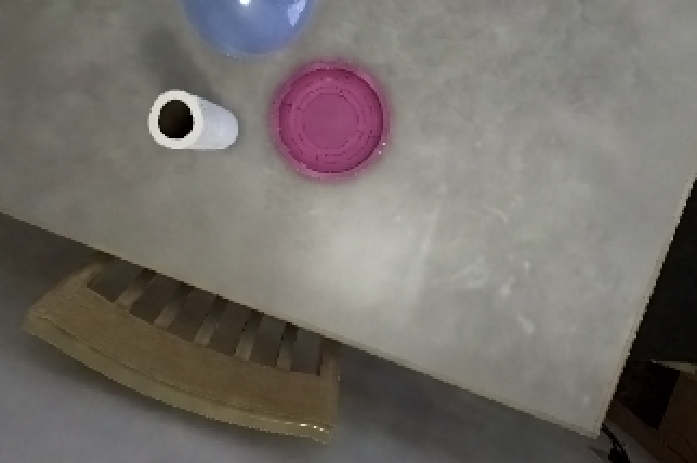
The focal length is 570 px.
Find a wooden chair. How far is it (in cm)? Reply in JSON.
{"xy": [695, 260], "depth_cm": 123.4}
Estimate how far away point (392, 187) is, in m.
0.880
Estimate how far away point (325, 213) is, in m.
0.870
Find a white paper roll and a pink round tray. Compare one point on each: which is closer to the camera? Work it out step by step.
White paper roll: pixel (176, 124), depth ~ 66.1 cm
Pink round tray: pixel (321, 113), depth ~ 86.8 cm
Compare the depths: 66.1 < 86.8
Closer: white paper roll
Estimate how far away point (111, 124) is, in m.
0.843
